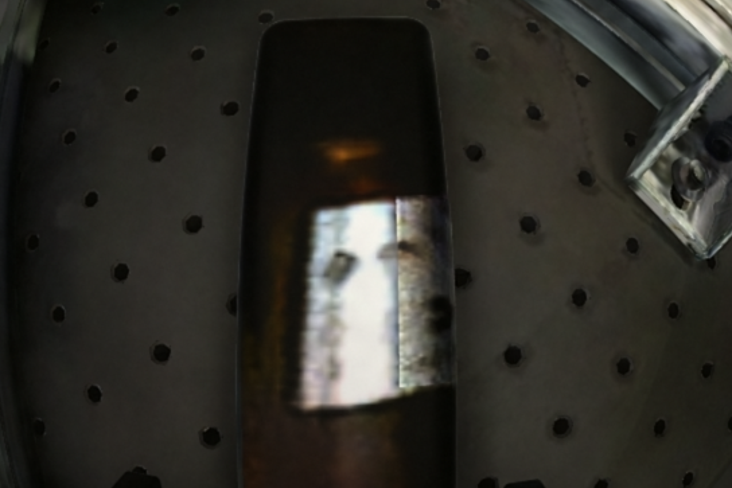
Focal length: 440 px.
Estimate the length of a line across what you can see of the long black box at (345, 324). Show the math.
Actual size ~ 4.2 cm
Opposite edges: (236, 324), (455, 324)
Size in pixels = 455 - 236 = 219 px
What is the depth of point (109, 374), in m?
0.100
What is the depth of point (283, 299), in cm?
8.0
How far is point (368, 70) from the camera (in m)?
0.096
